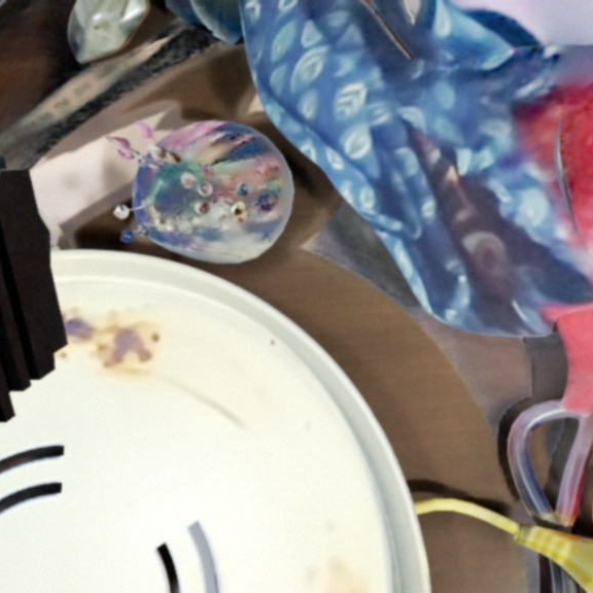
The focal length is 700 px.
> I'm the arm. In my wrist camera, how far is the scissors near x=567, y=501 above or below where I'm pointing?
0.174m down
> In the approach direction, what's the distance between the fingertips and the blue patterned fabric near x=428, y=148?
around 0.204m
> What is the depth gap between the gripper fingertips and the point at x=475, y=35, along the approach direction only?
around 0.214m
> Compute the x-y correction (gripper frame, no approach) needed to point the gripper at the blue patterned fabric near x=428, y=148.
0.017m right, 0.042m down
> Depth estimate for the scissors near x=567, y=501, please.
around 0.288m
